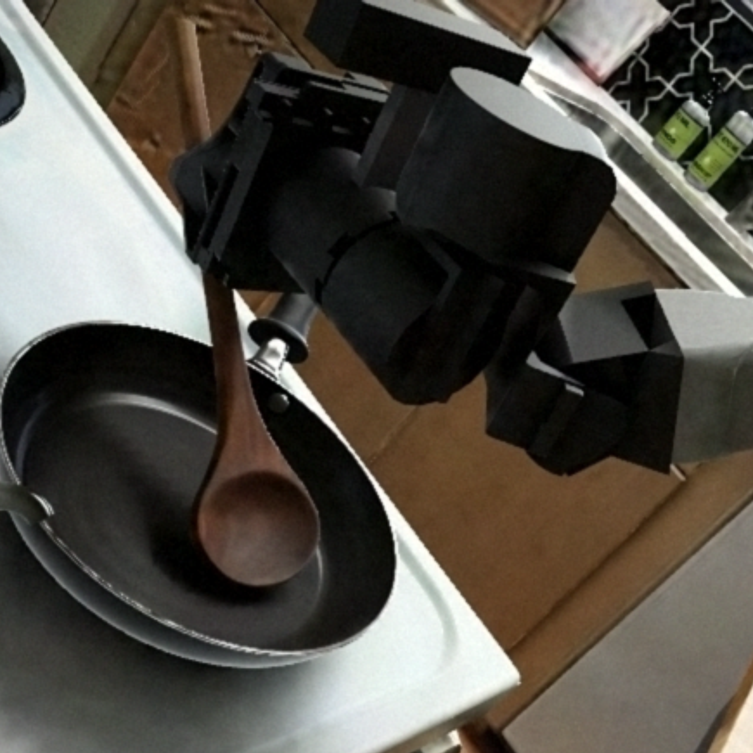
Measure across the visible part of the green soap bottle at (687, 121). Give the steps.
Actual span ≈ 18.5 cm
Endpoints: (661, 153), (720, 84)
Apparent span = √((720 − 661)² + (153 − 84)²) = 91 px
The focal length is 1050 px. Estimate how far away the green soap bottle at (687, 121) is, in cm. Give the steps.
Depth = focal length × actual span ÷ apparent span = 1050 × 18.5 ÷ 91 = 213.5 cm
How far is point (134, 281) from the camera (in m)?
0.65
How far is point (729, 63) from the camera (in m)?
2.28
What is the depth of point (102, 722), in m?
0.41
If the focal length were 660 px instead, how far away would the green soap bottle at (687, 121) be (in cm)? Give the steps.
Depth = focal length × actual span ÷ apparent span = 660 × 18.5 ÷ 91 = 134.2 cm
